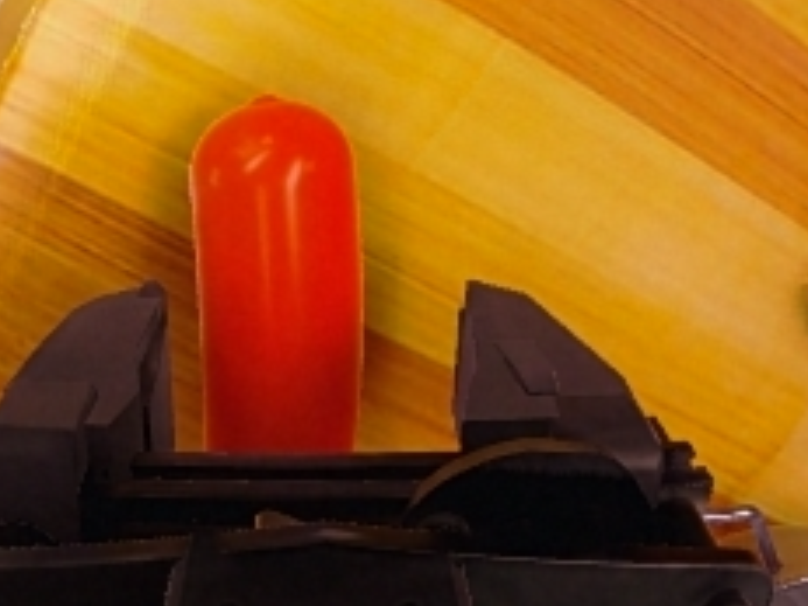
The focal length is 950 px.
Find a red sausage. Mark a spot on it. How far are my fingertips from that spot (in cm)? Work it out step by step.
Where the fingertips would meet: pixel (316, 359), depth ~ 15.4 cm
Red sausage: pixel (299, 397), depth ~ 15.1 cm
Ahead = object depth - fingertip depth = 15.1 - 15.4 = -0.3 cm
Right of the fingertips ~ -0.3 cm
Down from the fingertips ~ 0.6 cm
Straight-line distance = sqrt(ahead**2 + right**2 + down**2) = sqrt((-0.3)**2 + (-0.3)**2 + 0.6**2) = 0.7 cm
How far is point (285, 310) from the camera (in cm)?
14.7
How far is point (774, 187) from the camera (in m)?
0.173
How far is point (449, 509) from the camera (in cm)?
9.7
